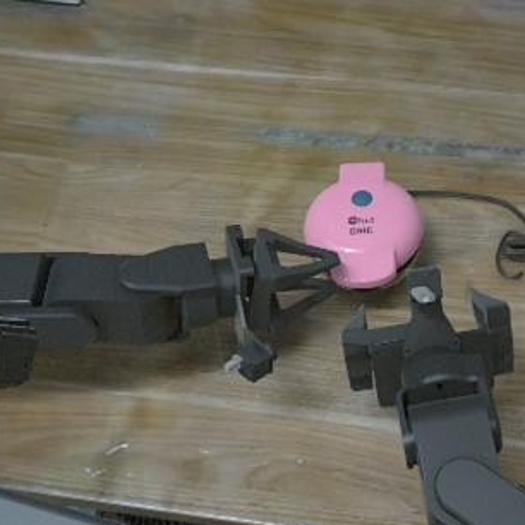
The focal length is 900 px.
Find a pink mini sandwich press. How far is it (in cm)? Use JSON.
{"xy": [359, 210], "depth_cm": 90.1}
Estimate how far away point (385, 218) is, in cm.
89.5
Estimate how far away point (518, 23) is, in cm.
114.9
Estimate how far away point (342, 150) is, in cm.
104.5
